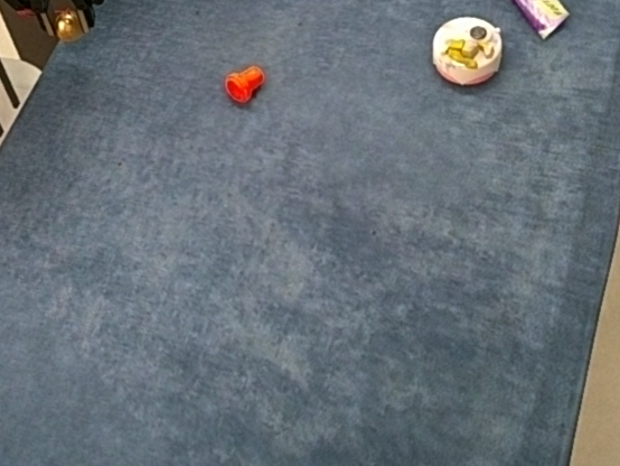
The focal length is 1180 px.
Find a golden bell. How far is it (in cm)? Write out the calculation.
Position in the image: (63, 25)
Edges: (62, 11), (73, 41)
Size in the image = sqrt((73 - 62)^2 + (41 - 11)^2) = 32 px
Real size: about 3.3 cm
Depth = focal length * real size / size in the image = 1180 * 3.3 / 32 = 121.7 cm
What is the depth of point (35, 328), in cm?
110.5
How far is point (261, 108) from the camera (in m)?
1.24
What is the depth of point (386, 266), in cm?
111.6
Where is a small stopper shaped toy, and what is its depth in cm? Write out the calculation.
Position in the image: (244, 86)
Edges: (231, 95), (257, 68)
Size in the image = sqrt((257 - 231)^2 + (95 - 68)^2) = 37 px
Real size: about 4.0 cm
Depth = focal length * real size / size in the image = 1180 * 4.0 / 37 = 127.6 cm
